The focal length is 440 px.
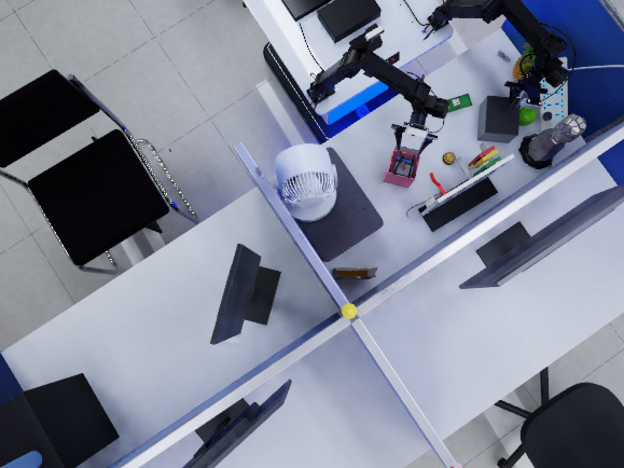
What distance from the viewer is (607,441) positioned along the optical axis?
1857 millimetres

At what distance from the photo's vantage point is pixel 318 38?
1899mm

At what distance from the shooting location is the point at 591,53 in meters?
1.545

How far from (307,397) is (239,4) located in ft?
7.546

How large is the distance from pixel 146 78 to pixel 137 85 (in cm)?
6.7

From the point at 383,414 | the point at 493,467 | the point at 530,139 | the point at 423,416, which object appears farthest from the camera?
the point at 493,467

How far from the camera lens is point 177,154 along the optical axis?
2603mm

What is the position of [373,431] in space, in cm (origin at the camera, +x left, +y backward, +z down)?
(-23.8, -165.7, 76.7)

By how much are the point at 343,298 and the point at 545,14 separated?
1.305 metres

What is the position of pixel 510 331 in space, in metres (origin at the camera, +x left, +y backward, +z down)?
(-0.786, -1.697, 0.387)

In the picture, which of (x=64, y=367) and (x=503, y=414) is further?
(x=503, y=414)

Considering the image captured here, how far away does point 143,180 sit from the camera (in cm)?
206.1

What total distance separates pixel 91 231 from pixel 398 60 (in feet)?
5.085

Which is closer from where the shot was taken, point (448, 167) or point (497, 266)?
point (497, 266)

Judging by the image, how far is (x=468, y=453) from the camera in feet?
7.591

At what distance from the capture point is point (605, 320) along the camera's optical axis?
1.692 meters

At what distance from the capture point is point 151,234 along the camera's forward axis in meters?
2.539
